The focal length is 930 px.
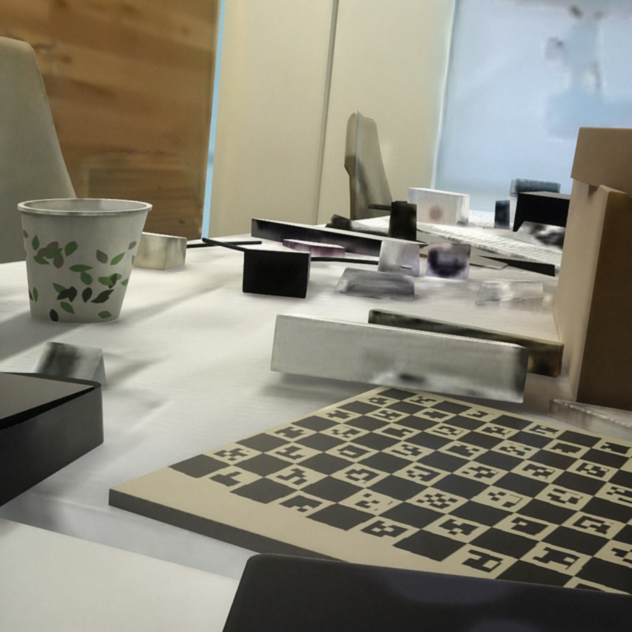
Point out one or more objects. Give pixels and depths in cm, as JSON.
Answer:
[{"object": "black block", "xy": [273, 279], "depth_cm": 92.1}, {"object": "paper cup", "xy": [87, 280], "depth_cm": 69.5}, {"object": "long white box", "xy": [346, 344], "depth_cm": 57.0}]

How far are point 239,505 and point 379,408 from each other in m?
0.17

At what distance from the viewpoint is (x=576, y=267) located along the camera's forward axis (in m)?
0.72

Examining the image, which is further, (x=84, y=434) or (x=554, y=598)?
(x=84, y=434)

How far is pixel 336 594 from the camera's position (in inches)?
9.27

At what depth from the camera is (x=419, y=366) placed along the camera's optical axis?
563mm

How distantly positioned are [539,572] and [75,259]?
1.515 feet

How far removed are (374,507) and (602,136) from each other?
0.37 meters

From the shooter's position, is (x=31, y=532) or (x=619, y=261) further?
(x=619, y=261)

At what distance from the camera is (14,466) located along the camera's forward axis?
0.37 meters

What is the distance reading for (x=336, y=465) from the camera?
16.41 inches

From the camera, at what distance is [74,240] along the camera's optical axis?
68.1 cm

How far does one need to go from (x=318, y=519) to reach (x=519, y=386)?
0.24 metres

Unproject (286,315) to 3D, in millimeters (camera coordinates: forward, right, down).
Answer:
(577, -19, 0)

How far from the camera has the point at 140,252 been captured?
1.03 metres

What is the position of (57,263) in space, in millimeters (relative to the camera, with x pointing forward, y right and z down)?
(687, -191, -39)

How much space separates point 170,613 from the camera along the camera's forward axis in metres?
0.29

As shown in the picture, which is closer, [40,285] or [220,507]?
[220,507]
